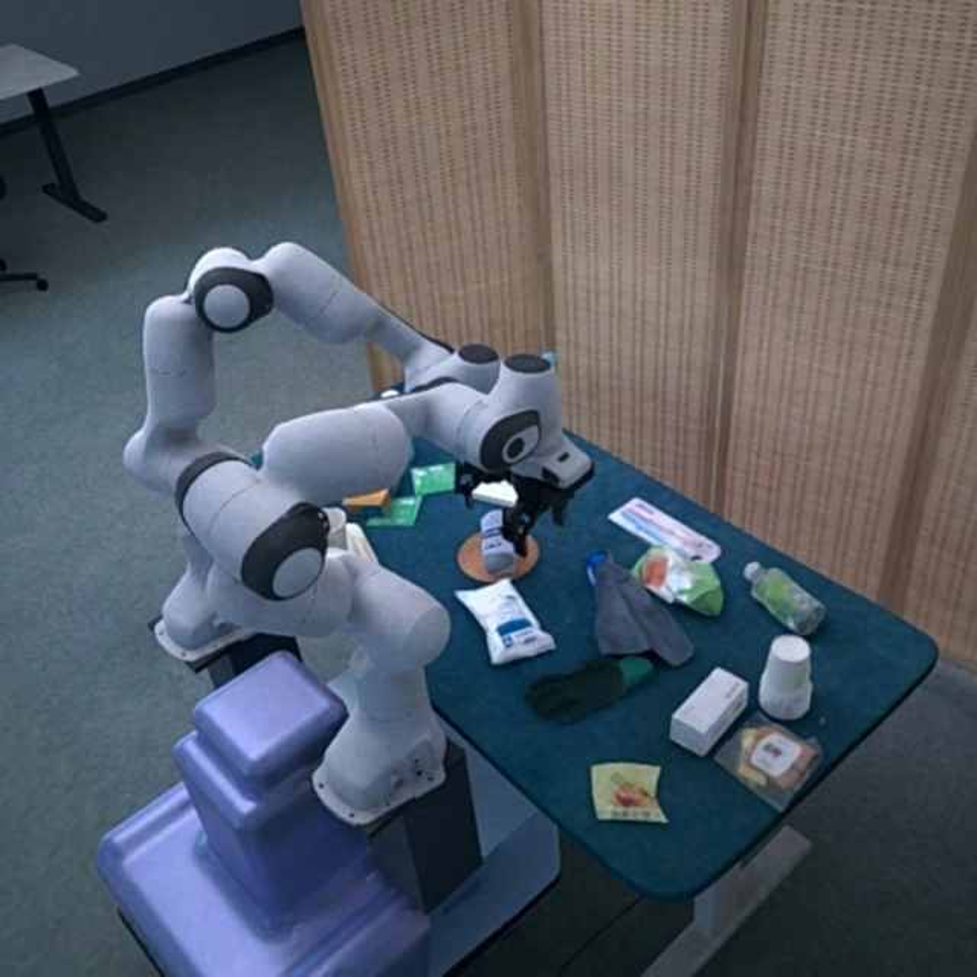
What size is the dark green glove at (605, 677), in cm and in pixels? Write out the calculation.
Actual size ~ 21.5 cm
Endpoints: (532, 708), (648, 660)
Size in pixels = sqrt((648 - 532)**2 + (708 - 660)**2) = 126 px
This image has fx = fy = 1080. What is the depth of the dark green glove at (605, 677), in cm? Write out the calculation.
Depth = focal length * actual size / size in pixels = 1080 * 21.5 / 126 = 184.3 cm
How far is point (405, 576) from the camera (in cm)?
209.1
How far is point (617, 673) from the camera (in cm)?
182.7
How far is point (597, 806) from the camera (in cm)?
164.2
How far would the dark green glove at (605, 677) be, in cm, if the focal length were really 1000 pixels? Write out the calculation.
Depth = focal length * actual size / size in pixels = 1000 * 21.5 / 126 = 170.6 cm
